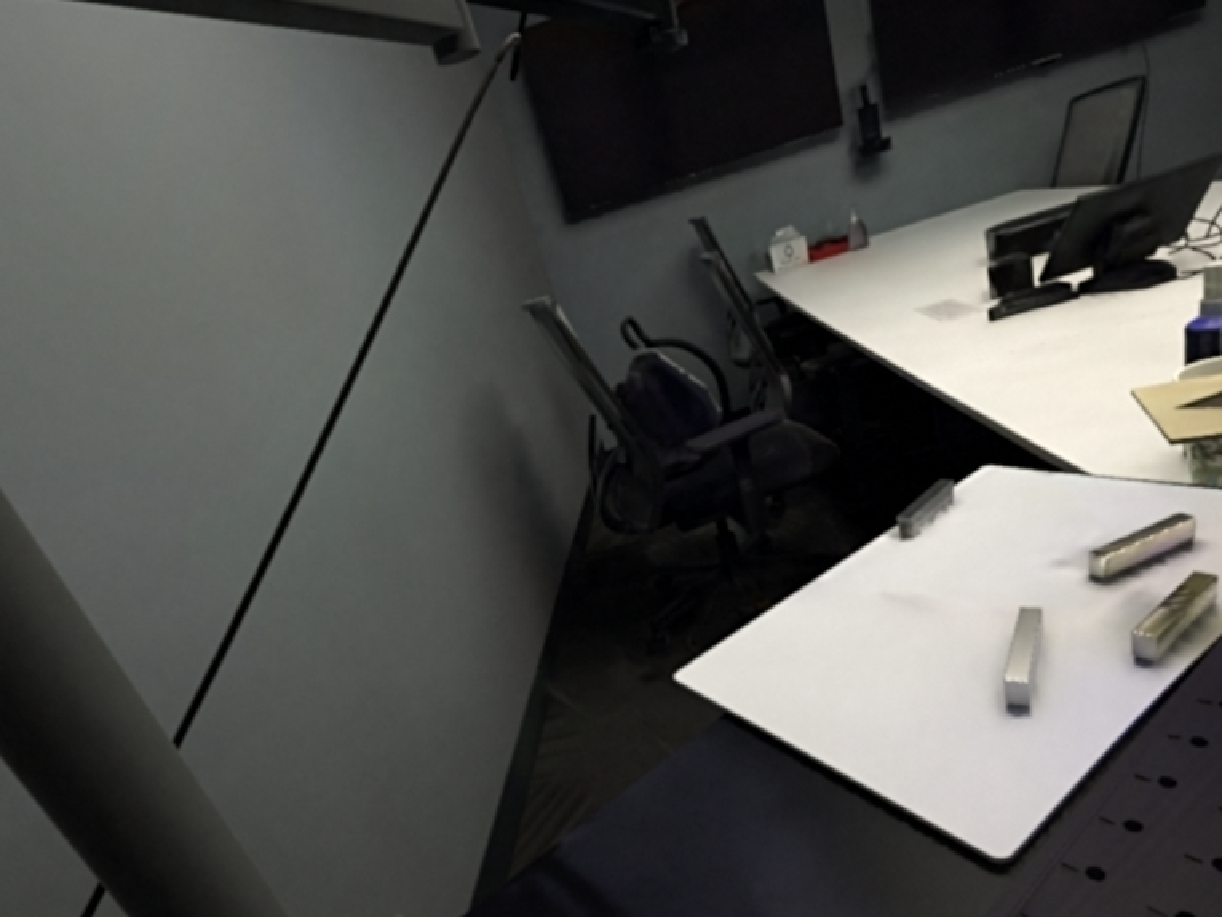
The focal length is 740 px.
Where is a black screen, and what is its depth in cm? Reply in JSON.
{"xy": [1099, 238], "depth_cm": 139.8}
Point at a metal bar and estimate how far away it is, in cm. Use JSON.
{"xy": [1021, 644], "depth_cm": 33.5}
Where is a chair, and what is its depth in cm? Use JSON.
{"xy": [730, 489], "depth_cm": 179.5}
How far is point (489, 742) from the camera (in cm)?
156.0
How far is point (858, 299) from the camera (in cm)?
206.6
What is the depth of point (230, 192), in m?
1.123
